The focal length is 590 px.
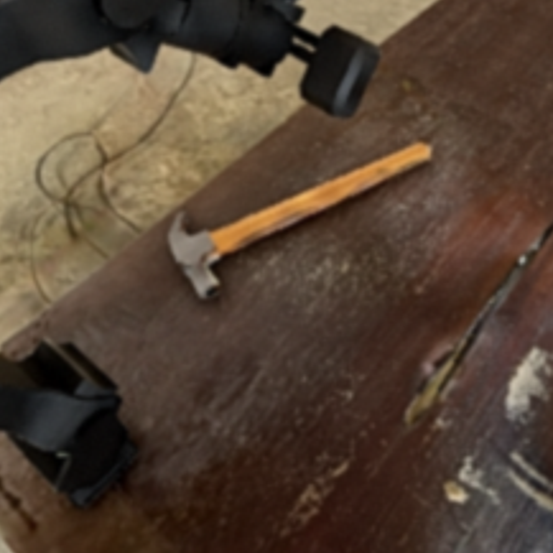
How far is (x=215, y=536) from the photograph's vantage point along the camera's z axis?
0.589 metres

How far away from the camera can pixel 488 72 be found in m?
0.872

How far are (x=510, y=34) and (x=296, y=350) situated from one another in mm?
674

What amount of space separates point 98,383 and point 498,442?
1.234 ft

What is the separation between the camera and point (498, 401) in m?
0.609

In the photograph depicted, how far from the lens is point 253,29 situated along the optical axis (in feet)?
1.302

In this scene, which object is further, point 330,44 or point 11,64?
point 330,44

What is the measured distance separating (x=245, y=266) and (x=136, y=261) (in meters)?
0.133

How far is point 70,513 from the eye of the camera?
619mm

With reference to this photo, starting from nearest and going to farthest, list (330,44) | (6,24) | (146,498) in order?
(6,24) < (330,44) < (146,498)

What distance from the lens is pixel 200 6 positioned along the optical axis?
354 mm

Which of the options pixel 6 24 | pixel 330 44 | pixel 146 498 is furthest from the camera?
pixel 146 498

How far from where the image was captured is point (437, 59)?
900 mm

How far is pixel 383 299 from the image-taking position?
0.687m

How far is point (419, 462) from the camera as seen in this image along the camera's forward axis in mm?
592

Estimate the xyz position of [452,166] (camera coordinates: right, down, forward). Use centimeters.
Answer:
(24.8, -15.5, 77.8)

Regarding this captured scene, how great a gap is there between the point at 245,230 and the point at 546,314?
37.0 centimetres

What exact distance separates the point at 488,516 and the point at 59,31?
0.527 meters

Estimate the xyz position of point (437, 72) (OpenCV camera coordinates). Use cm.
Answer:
(26.1, -33.3, 88.3)

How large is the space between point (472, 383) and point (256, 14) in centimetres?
43.6

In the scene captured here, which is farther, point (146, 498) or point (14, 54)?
point (146, 498)

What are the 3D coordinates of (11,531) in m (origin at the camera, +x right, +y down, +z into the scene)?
(-0.225, 0.217, 0.619)
